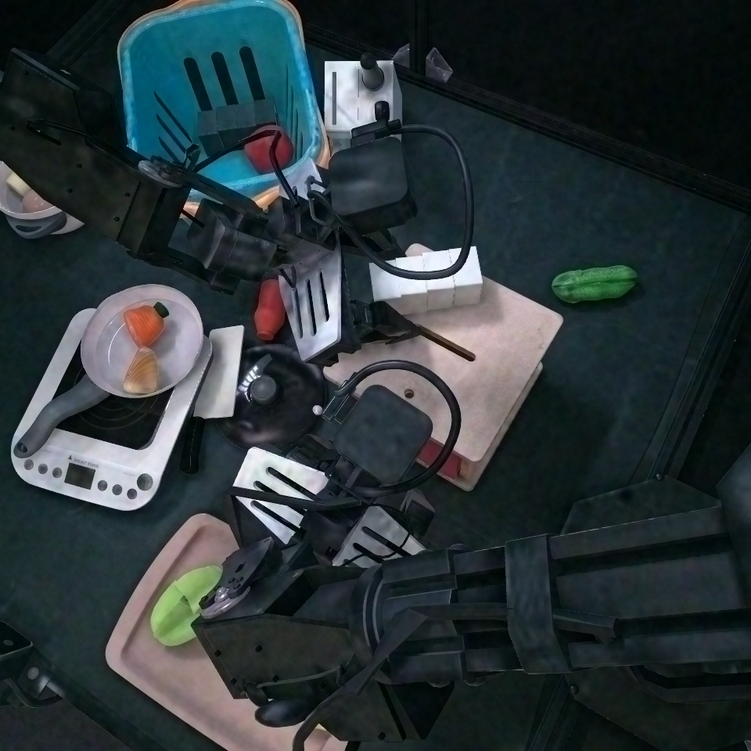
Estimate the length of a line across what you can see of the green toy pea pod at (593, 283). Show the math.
True span ≈ 8.5 cm
Edge pixels: (552, 289), (636, 278)
Span in pixels = √((636 − 552)² + (289 − 278)²) = 85 px
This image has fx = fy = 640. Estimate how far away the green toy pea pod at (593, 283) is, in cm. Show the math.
Distance from the camera = focal length × true span / span in pixels = 640 × 8.5 / 85 = 64.0 cm
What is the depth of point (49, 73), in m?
0.354
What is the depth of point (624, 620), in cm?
19.7
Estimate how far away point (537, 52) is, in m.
0.685
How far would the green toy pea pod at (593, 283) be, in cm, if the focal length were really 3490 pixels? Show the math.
Distance from the camera = focal length × true span / span in pixels = 3490 × 8.5 / 85 = 349.0 cm
